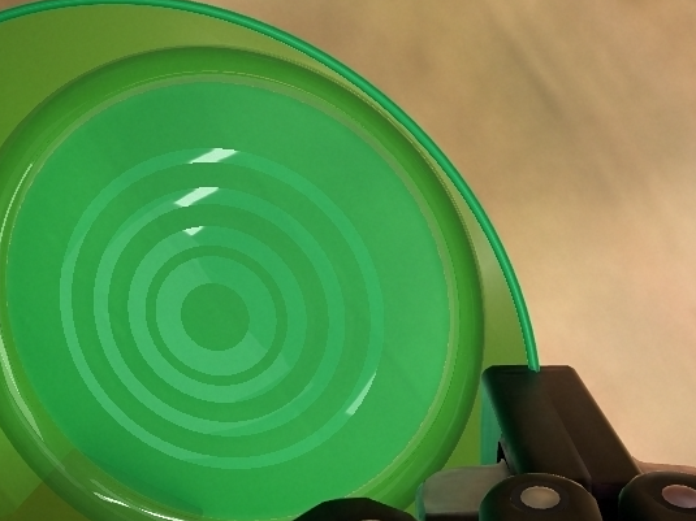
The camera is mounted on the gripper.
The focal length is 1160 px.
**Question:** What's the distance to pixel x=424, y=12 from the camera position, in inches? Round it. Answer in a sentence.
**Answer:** Pixel x=424, y=12 sits 9 inches from the camera.

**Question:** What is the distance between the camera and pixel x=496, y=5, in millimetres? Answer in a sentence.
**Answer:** The camera is separated from pixel x=496, y=5 by 221 millimetres.

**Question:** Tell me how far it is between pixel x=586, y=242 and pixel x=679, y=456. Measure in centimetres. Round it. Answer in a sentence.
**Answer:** Taking depth into account, pixel x=586, y=242 and pixel x=679, y=456 are 5 centimetres apart.

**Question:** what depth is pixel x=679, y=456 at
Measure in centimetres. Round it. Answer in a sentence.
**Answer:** Pixel x=679, y=456 is at a depth of 24 centimetres.

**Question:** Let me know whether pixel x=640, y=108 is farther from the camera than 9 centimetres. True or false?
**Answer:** True.

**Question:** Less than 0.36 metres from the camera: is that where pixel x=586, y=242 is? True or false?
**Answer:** True.

